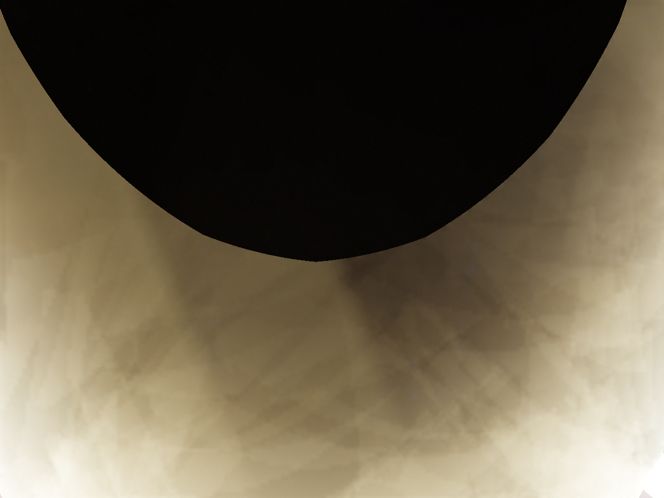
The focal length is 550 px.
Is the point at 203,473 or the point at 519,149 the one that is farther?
the point at 519,149

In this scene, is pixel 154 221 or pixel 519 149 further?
pixel 519 149

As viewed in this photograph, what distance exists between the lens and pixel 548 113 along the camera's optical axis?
0.074m

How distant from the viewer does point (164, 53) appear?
0.078 metres

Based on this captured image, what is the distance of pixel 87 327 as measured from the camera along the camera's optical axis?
0.021 m

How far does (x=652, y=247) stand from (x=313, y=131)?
0.250 ft

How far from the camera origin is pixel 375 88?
88 millimetres

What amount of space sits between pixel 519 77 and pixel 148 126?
0.176 ft

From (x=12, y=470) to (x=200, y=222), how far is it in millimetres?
65

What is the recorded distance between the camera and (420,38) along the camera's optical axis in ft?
0.267

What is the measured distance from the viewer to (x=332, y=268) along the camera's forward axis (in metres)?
0.018

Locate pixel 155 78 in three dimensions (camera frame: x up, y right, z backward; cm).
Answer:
(2.5, -2.5, -7.8)

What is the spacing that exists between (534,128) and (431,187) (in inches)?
0.83

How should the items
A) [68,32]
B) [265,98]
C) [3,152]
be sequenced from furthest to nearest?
[265,98] > [68,32] > [3,152]

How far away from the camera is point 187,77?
0.081 m

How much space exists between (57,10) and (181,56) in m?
0.018

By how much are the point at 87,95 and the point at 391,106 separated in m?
0.045

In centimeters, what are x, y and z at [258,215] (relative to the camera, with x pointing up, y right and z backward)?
(0.6, -1.3, -9.9)

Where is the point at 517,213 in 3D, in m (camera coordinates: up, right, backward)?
(0.001, 0.006, -0.018)

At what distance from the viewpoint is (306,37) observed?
84 millimetres

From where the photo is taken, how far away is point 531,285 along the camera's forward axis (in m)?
0.020

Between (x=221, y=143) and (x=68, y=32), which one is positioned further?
(x=221, y=143)

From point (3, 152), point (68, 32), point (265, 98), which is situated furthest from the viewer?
point (265, 98)
